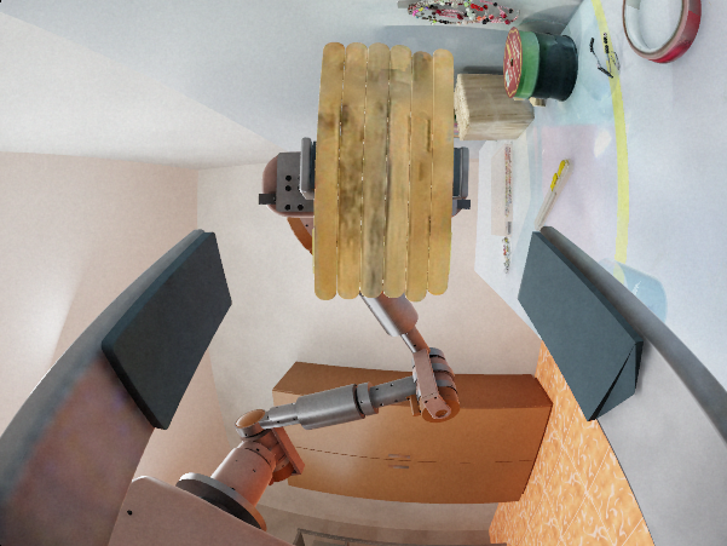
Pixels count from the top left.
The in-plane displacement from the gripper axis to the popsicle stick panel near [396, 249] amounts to 9 millimeters to the right and 21 millimeters down.
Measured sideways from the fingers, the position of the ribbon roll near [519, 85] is 160 millimeters to the right.
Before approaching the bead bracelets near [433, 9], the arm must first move 68 millimeters to the right and 156 millimeters up.
